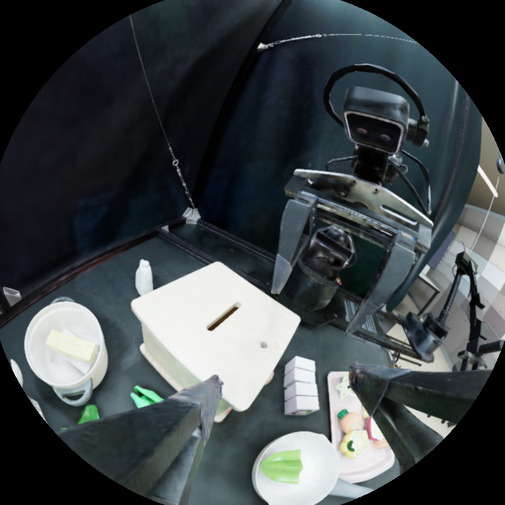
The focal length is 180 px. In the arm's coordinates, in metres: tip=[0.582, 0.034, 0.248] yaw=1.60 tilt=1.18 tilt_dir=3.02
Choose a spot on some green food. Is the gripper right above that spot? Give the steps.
Green food: pixel (273, 459)
Going straight down, the gripper lands at: (214, 424)
Offset right in the picture ≈ 0.068 m
Offset up in the picture ≈ -0.048 m
Picture right, in the arm's axes = (cos(yaw), sin(yaw)) = (cos(1.60), sin(1.60)) = (-0.029, 1.000)
Picture up, in the arm's axes = (-sin(yaw), cos(yaw)) = (-1.000, -0.029)
Move = offset right × picture right + offset up × picture up = 0.068 × (-0.029, 1.000) + (-0.048) × (-1.000, -0.029) = (0.046, 0.069) m
Target = tip + move = (0.582, 0.034) + (0.046, 0.069) = (0.628, 0.103) m
Distance to move = √(0.046² + 0.069²) = 0.083 m
Lined up (within 0.02 m)? 0.083 ≥ 0.02, so no
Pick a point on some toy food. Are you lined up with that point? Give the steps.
Toy food: pixel (351, 417)
Going straight down, the gripper lands at: (214, 424)
Offset right in the picture ≈ 0.196 m
Offset up in the picture ≈ -0.005 m, after correcting for the viewing angle (in raw pixels, the point is above the landing spot)
Picture right, in the arm's axes = (cos(yaw), sin(yaw)) = (cos(1.60), sin(1.60)) = (-0.029, 1.000)
Picture up, in the arm's axes = (-sin(yaw), cos(yaw)) = (-1.000, -0.029)
Move = offset right × picture right + offset up × picture up = 0.196 × (-0.029, 1.000) + (-0.005) × (-1.000, -0.029) = (-0.001, 0.196) m
Target = tip + move = (0.582, 0.034) + (-0.001, 0.196) = (0.581, 0.230) m
Distance to move = √((-0.001)² + 0.196²) = 0.196 m
Lined up (within 0.02 m)? 0.196 ≥ 0.02, so no
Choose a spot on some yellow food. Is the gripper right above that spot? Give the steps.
Yellow food: pixel (79, 347)
Going straight down, the gripper lands at: (214, 424)
Offset right in the picture ≈ -0.184 m
Offset up in the picture ≈ 0.025 m
Picture right, in the arm's axes = (cos(yaw), sin(yaw)) = (cos(1.60), sin(1.60)) = (-0.029, 1.000)
Picture up, in the arm's axes = (-sin(yaw), cos(yaw)) = (-1.000, -0.029)
Move = offset right × picture right + offset up × picture up = -0.184 × (-0.029, 1.000) + 0.025 × (-1.000, -0.029) = (-0.020, -0.185) m
Target = tip + move = (0.582, 0.034) + (-0.020, -0.185) = (0.562, -0.151) m
Distance to move = √((-0.020)² + (-0.185)²) = 0.186 m
Lined up (within 0.02 m)? 0.186 ≥ 0.02, so no
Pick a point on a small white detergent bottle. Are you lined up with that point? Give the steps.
Small white detergent bottle: pixel (146, 279)
Going straight down, the gripper lands at: (214, 424)
Offset right in the picture ≈ -0.156 m
Offset up in the picture ≈ 0.184 m
Picture right, in the arm's axes = (cos(yaw), sin(yaw)) = (cos(1.60), sin(1.60)) = (-0.029, 1.000)
Picture up, in the arm's axes = (-sin(yaw), cos(yaw)) = (-1.000, -0.029)
Move = offset right × picture right + offset up × picture up = -0.156 × (-0.029, 1.000) + 0.184 × (-1.000, -0.029) = (-0.179, -0.161) m
Target = tip + move = (0.582, 0.034) + (-0.179, -0.161) = (0.403, -0.127) m
Distance to move = √((-0.179)² + (-0.161)²) = 0.241 m
Lined up (within 0.02 m)? 0.241 ≥ 0.02, so no
